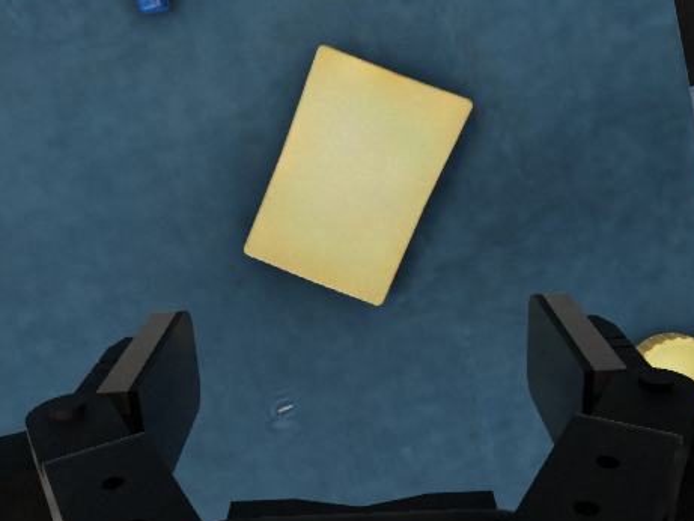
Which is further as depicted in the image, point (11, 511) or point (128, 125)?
point (128, 125)

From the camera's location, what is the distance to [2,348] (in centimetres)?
37.2

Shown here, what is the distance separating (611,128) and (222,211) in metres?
0.188

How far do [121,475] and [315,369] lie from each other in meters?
0.294

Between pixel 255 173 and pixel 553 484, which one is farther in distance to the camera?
pixel 255 173

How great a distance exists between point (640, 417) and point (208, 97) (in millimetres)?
291

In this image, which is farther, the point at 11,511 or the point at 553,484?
the point at 11,511

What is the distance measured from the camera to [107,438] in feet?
0.332

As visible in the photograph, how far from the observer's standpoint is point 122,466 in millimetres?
86

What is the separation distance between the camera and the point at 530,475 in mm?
387

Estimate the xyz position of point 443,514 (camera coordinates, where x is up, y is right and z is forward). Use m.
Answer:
(-0.028, 0.011, 0.084)

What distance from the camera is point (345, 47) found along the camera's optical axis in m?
0.350

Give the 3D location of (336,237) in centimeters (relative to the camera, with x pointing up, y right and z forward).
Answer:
(1.0, -0.5, 33.8)

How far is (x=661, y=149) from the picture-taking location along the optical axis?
14.15 inches

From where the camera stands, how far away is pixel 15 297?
1.207ft

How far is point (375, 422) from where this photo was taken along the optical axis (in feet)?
1.250

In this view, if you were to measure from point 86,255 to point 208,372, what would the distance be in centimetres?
8.2
